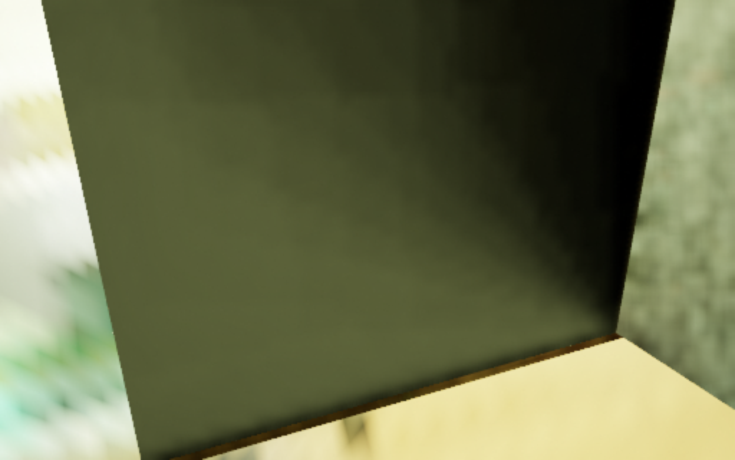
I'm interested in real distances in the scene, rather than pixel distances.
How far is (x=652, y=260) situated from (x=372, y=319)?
1.109 meters

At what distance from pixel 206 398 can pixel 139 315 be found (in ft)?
1.146

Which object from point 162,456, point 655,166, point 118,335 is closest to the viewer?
point 118,335

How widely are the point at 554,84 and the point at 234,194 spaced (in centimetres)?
106.1

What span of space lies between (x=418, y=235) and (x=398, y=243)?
0.239 feet

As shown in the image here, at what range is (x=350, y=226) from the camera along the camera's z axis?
1644 mm

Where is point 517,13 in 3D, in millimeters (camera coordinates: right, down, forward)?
(442, -636, 1613)

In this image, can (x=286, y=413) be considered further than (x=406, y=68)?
Yes

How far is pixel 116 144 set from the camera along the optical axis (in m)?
1.323

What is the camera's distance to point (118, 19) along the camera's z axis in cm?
123.6

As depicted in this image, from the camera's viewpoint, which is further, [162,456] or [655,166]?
[655,166]

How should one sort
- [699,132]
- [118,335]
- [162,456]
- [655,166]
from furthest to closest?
[655,166] > [699,132] > [162,456] > [118,335]

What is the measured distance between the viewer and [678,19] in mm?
1821

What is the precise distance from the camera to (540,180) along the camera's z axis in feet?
6.107

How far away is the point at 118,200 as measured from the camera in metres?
1.368

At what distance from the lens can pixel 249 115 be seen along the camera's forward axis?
4.655ft

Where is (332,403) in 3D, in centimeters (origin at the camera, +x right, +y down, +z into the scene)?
(-11.9, 58.4, 184.7)

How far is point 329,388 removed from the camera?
182.2 centimetres

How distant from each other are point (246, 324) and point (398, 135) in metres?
0.713

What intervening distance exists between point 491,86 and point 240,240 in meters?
0.877

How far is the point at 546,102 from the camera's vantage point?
176.1cm

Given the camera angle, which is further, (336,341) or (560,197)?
(560,197)

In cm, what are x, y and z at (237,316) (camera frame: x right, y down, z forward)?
(-38.0, 25.4, 160.3)
